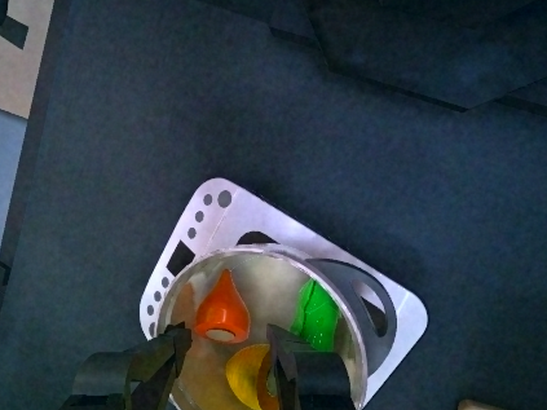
Determine the left-right offset of pixel (82, 172) from the fingertips. 6.1 in to the left
How far apart sideways are the gripper tips and pixel (494, 330), and in what direction? 6.9 in to the right
Give the depth of pixel (82, 172) relative to the camera. 11.5 in
On which side, left or right, of the fingers is pixel (133, 210)? left
how far forward must the claw go to be level with pixel (494, 330) 0.4 in
How much more must the gripper move forward for its fingers to be level with pixel (133, 210)? 3.8 in
